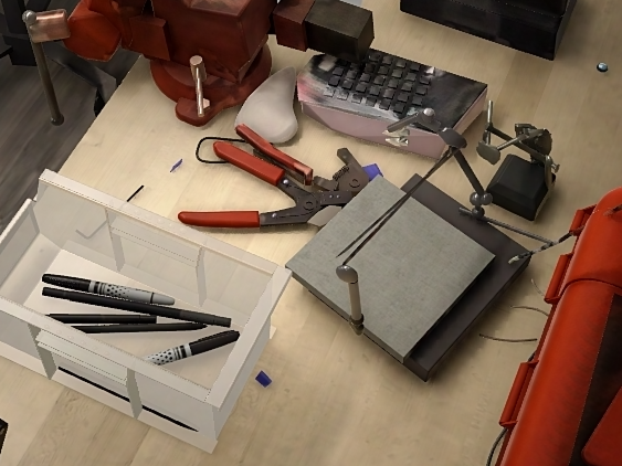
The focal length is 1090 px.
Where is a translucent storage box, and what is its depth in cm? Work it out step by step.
Position in the image: (64, 236)
Edges: (78, 392), (160, 215)
Apparent span = sqrt((160 - 78)^2 + (392 - 215)^2) = 195 px
True span: about 19.0 cm
Depth = focal length * true span / apparent span = 1090 * 19.0 / 195 = 106.2 cm
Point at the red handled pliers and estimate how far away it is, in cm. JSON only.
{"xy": [319, 204], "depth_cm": 115.1}
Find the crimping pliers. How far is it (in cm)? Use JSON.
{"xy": [354, 171], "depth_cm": 118.0}
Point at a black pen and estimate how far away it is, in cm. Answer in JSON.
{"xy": [148, 319], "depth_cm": 106.5}
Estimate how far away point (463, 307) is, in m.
1.058
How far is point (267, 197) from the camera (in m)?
1.169
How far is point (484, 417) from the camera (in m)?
1.015
